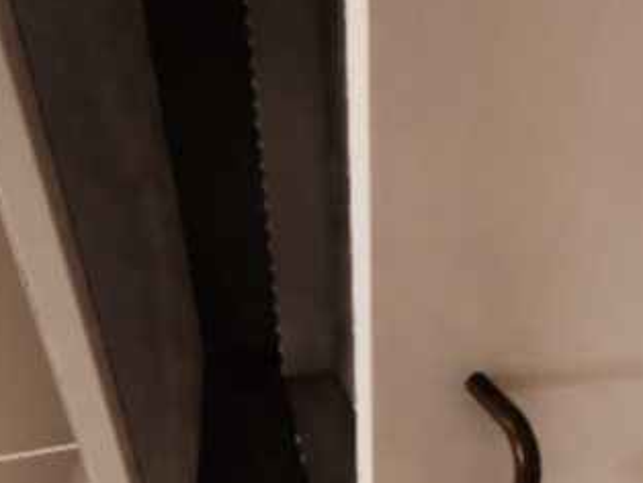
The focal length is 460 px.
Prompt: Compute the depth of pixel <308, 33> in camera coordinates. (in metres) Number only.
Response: 0.607

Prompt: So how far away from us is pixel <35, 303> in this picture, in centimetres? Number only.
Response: 27.6

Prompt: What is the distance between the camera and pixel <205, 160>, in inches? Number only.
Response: 32.6

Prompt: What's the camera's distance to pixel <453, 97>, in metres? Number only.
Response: 0.104

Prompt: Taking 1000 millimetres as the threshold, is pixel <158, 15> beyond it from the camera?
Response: Nope

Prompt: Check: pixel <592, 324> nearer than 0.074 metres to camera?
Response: Nope

